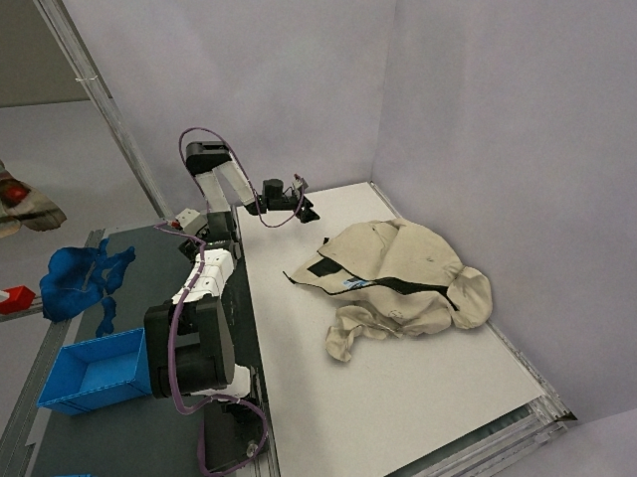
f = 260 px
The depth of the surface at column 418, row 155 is 1.012 meters.
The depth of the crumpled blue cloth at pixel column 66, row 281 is 0.917 meters.
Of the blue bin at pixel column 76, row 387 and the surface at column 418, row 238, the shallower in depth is the blue bin at pixel column 76, row 387.
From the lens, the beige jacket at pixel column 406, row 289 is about 0.920 meters away.
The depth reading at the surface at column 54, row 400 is 0.604 meters.
